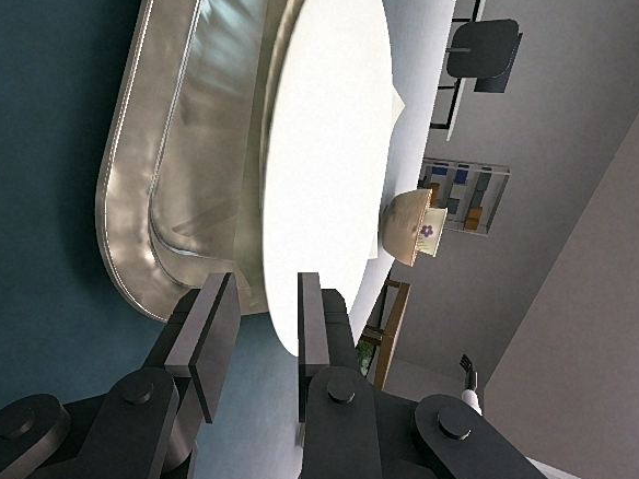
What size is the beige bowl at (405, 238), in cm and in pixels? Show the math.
Physical span ≈ 9.8 cm
Edge pixels: (393, 256), (410, 191)
Span in pixels = sqrt((410 - 393)^2 + (256 - 191)^2) = 67 px
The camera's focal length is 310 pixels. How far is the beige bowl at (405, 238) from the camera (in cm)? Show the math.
Distance = focal length * physical span / span in pixels = 310 * 9.8 / 67 = 45.3 cm
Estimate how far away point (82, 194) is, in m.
0.074
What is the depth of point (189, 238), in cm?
10.9
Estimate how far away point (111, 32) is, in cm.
7.1
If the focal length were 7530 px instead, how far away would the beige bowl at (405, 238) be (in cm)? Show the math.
Distance = focal length * physical span / span in pixels = 7530 * 9.8 / 67 = 1101.4 cm
